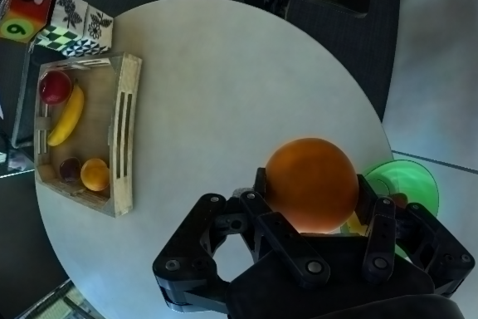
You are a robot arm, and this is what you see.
Please report the up or down distance, in the wrist camera image, between the gripper's pointing line and the yellow-orange fruit at (90, 179). Down: 7.9 cm
Please report the up or down distance, in the wrist camera image, between the gripper's pointing line and the picture cube at (43, 18). Up: 19.7 cm
Please report the up or down distance, in the wrist camera image, between the gripper's pointing line and the cube at (96, 30). Up: 18.2 cm
Give me the side offset to the yellow-orange fruit at (90, 179), measured from the fingertips. Left: 34.4 cm
What's the along-axis gap between the gripper tips and the picture cube at (43, 18)? Roughly 5.9 cm
Tell me whether the jaws would still fall short of the cube at (96, 30) once pushed 28 cm along their axis. No
Tell me whether the jaws would still fall short of the yellow-orange fruit at (90, 179) once pushed 6 cm along their axis. Yes
